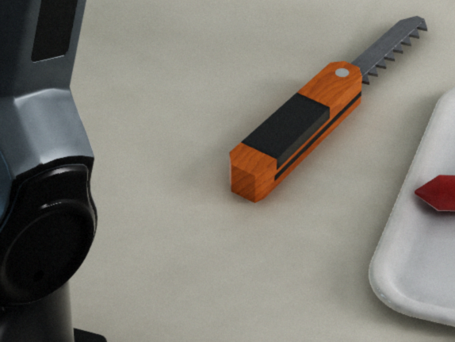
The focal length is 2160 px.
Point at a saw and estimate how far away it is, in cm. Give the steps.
Pixel: (277, 158)
Edge pixels: (306, 83), (342, 120)
Size in the image = sqrt((342 - 306)**2 + (120 - 83)**2) = 52 px
Physical size ~ 3.0 cm
Depth = focal length * physical size / size in the image = 2160 * 3.0 / 52 = 124.6 cm
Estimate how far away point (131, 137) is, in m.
1.220
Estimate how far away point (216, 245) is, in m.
1.152
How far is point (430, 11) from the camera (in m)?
1.317
